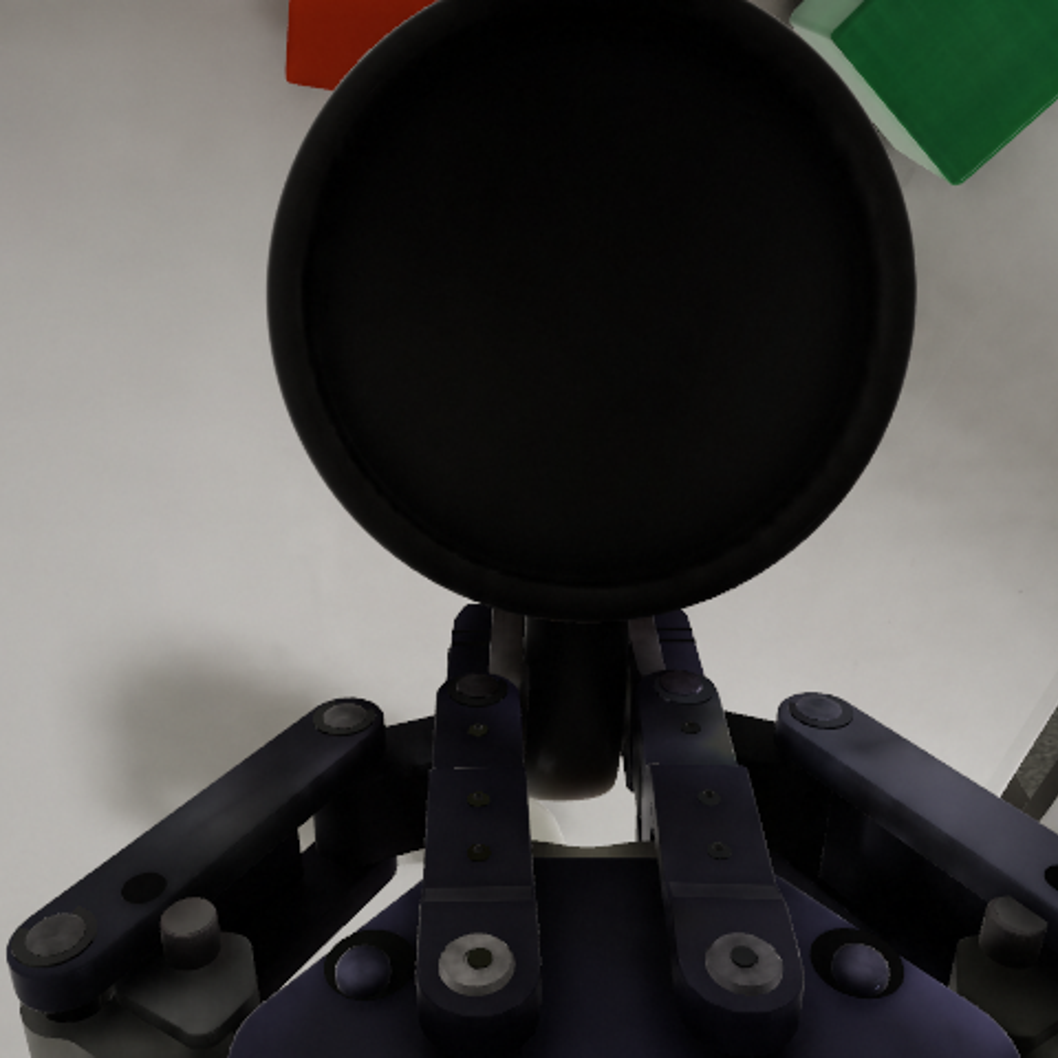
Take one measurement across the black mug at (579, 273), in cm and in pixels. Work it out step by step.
Actual size ≈ 8.5 cm
Edges: (412, 17), (771, 566)
Size in pixels = √((771 - 412)² + (566 - 17)²) = 656 px
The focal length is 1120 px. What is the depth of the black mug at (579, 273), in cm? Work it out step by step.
Depth = focal length × actual size / size in pixels = 1120 × 8.5 / 656 = 14.5 cm
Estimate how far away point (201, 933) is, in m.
0.122
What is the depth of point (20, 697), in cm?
41.2
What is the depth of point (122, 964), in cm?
12.0
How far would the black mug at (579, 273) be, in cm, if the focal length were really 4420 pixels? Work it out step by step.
Depth = focal length × actual size / size in pixels = 4420 × 8.5 / 656 = 57.3 cm
